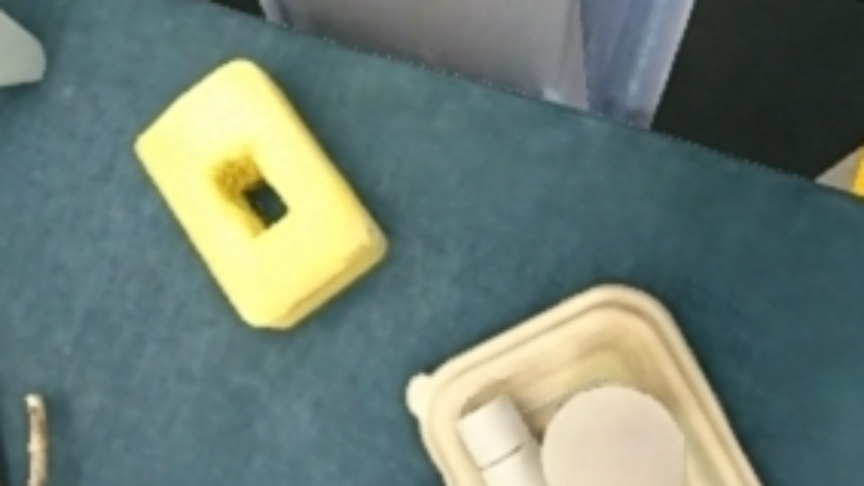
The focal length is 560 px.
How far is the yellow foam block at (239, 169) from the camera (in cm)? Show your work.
Actual size ≈ 11.5 cm
Edge pixels: (186, 93), (329, 299)
Size in the image = √((329 - 186)² + (299 - 93)²) = 251 px
Depth = focal length · actual size / size in the image = 560 · 11.5 / 251 = 25.7 cm
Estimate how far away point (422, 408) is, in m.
0.263
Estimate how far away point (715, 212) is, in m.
0.263
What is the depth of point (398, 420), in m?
0.274
